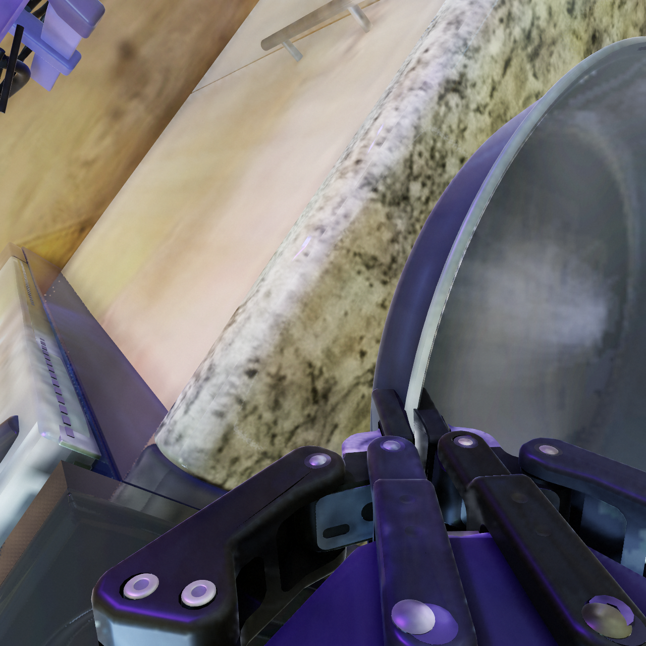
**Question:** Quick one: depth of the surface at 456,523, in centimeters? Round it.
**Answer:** Approx. 12 centimeters.

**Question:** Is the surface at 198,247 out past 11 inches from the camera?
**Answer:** Yes.

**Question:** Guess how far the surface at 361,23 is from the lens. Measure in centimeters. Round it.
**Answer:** Approx. 46 centimeters.

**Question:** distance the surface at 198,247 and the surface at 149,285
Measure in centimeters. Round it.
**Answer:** Approx. 8 centimeters.

